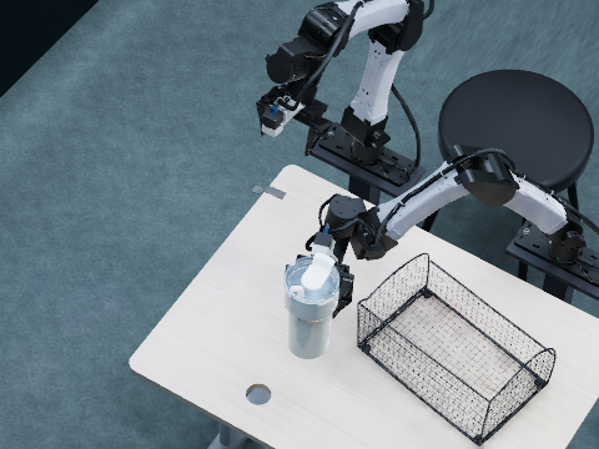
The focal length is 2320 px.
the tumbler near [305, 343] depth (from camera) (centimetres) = 427
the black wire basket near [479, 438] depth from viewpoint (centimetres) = 438
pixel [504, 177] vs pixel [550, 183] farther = pixel [550, 183]
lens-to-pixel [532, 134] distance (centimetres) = 508
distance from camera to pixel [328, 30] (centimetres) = 426
